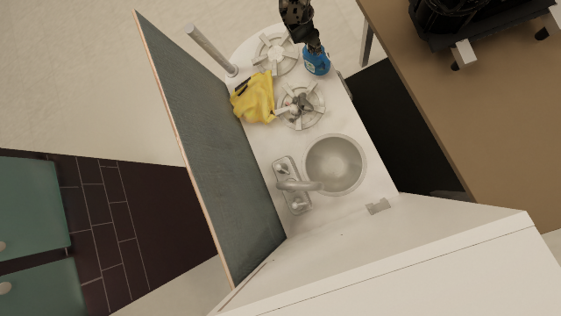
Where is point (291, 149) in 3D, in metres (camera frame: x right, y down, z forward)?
(0.029, -0.022, 0.619)

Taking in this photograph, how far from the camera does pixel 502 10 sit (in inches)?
15.43

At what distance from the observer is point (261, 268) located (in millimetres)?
371

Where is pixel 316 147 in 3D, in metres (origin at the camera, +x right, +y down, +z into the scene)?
(0.095, -0.029, 0.619)

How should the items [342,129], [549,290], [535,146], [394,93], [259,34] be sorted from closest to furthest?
[549,290] → [535,146] → [342,129] → [259,34] → [394,93]

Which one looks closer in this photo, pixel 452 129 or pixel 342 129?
pixel 452 129

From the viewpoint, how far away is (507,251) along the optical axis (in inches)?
7.14

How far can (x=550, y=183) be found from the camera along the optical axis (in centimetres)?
39.2

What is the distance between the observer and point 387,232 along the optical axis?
0.918ft

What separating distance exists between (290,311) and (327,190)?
39.0 centimetres

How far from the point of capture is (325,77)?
616mm

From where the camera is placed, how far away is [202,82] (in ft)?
1.754

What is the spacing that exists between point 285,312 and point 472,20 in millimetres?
544

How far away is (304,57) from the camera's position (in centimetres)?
56.2

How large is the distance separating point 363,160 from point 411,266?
1.279 feet

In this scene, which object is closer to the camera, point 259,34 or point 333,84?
point 333,84

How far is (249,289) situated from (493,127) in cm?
49.8
